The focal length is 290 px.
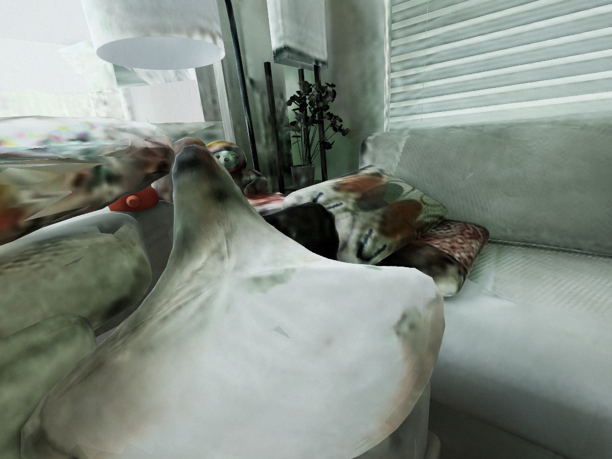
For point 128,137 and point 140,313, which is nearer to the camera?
point 140,313

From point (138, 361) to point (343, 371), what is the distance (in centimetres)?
21.7

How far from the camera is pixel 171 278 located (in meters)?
0.33

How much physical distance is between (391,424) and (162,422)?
0.24 meters

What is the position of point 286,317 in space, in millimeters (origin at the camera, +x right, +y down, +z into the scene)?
(-21, 96, 310)

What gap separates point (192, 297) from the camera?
316 millimetres

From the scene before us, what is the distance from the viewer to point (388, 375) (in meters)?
0.31

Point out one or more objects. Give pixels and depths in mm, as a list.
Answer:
- flowered pillow (75,155): 388 mm

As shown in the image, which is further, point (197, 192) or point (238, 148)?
point (238, 148)

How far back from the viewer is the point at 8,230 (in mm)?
323

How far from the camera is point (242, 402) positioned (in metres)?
0.29

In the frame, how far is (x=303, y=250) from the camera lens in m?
0.36

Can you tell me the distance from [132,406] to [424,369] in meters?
0.31

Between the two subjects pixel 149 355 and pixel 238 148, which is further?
pixel 238 148

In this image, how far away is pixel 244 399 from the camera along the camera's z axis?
0.963 feet

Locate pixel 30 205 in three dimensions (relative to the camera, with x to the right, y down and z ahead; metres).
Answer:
(-0.322, -0.028, 0.334)

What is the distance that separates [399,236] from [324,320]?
0.41 metres

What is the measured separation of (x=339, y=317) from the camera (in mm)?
310
